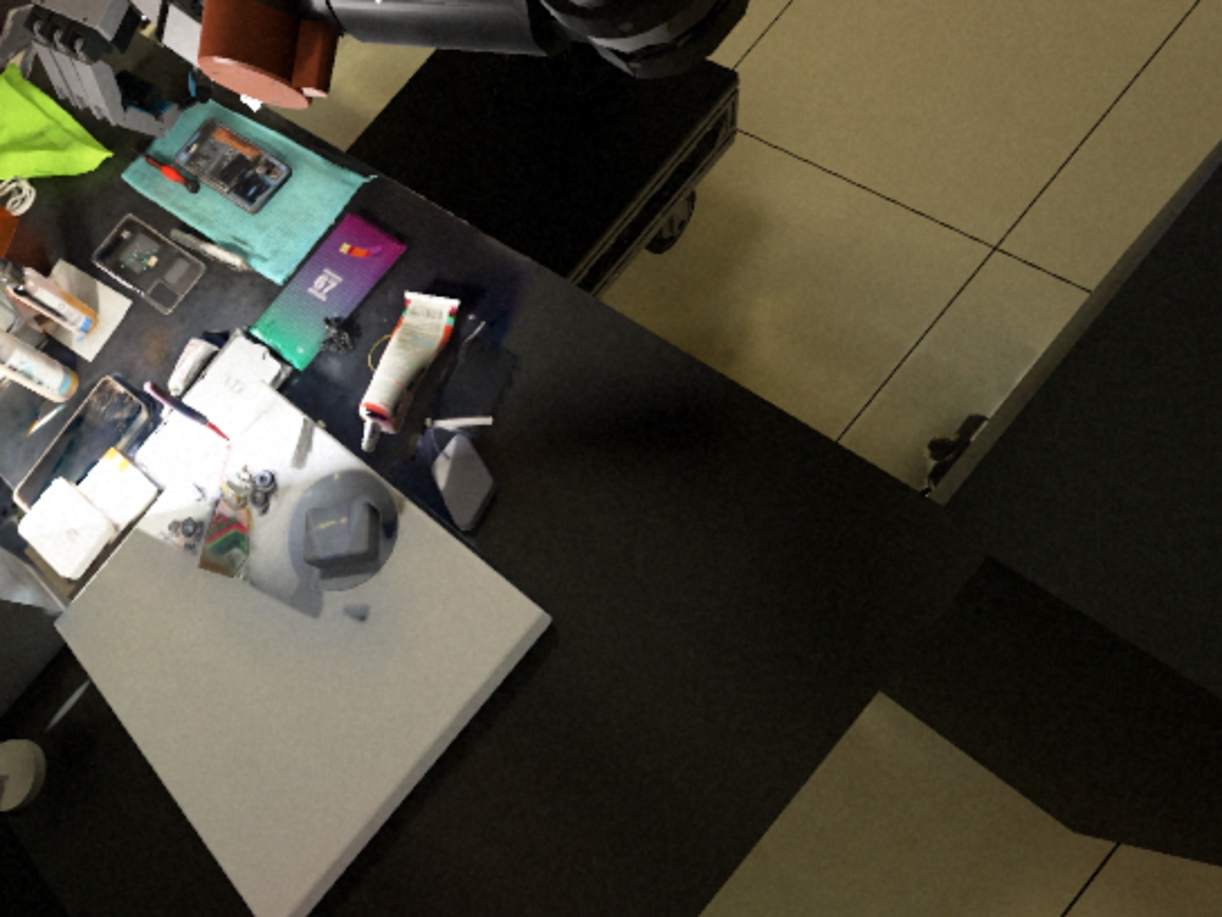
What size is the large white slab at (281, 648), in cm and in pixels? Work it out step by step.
Actual size ≈ 31.8 cm
Opposite edges: (165, 786), (407, 499)
Size in pixels = √((407 − 165)² + (786 − 499)²) = 375 px
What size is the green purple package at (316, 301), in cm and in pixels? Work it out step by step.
Actual size ≈ 16.8 cm
Opposite edges: (276, 350), (379, 227)
Size in pixels = √((379 − 276)² + (350 − 227)²) = 160 px
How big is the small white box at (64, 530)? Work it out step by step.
Actual size ≈ 7.0 cm
Opposite edges: (41, 554), (92, 503)
Size in pixels = √((92 − 41)² + (554 − 503)²) = 72 px
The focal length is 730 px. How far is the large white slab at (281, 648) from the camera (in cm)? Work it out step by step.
Distance from the camera = focal length × actual size / size in pixels = 730 × 31.8 / 375 = 61.9 cm
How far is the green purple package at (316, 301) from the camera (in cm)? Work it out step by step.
Distance from the camera = focal length × actual size / size in pixels = 730 × 16.8 / 160 = 76.7 cm
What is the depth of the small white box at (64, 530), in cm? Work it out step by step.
Distance from the camera = focal length × actual size / size in pixels = 730 × 7.0 / 72 = 71.0 cm
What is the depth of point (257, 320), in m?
0.776
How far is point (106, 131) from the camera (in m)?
0.920
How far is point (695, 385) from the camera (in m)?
0.633
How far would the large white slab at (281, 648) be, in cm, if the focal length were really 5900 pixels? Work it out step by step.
Distance from the camera = focal length × actual size / size in pixels = 5900 × 31.8 / 375 = 500.3 cm
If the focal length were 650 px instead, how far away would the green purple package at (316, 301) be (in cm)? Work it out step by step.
Distance from the camera = focal length × actual size / size in pixels = 650 × 16.8 / 160 = 68.2 cm
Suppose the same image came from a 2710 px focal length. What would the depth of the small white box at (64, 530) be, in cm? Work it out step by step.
Distance from the camera = focal length × actual size / size in pixels = 2710 × 7.0 / 72 = 263.5 cm
